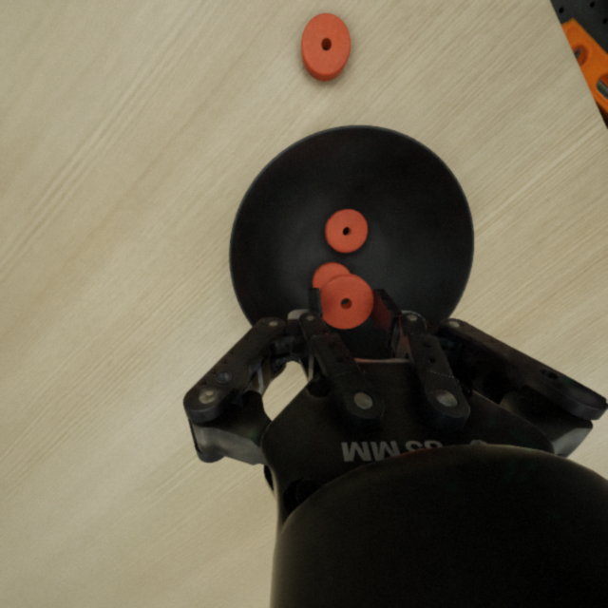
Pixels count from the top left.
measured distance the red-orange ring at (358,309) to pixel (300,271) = 9 centimeters
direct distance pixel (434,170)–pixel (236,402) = 18 centimeters
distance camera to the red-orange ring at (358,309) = 17 centimeters
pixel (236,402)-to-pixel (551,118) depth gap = 12 centimeters
